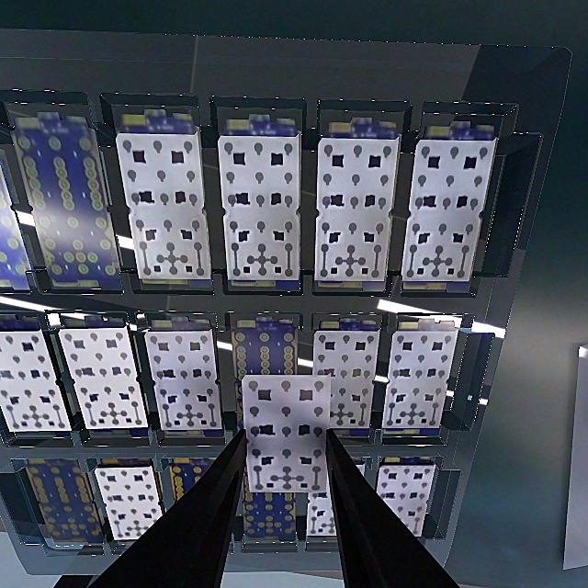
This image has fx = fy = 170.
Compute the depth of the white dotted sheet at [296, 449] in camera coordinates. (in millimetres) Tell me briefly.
Roughly 90 millimetres.

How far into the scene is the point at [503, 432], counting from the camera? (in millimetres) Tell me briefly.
Depth: 147 millimetres.

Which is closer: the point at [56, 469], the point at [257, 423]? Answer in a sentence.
It looks like the point at [257, 423] is nearer.

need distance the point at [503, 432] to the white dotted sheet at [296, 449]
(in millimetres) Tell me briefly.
Best guess: 192 millimetres.

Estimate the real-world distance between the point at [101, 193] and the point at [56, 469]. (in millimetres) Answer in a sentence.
I'd say 210 millimetres.

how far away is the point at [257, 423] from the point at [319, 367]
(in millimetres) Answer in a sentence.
I'd say 50 millimetres.

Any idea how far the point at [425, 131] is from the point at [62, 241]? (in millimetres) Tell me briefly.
Looks like 217 millimetres.

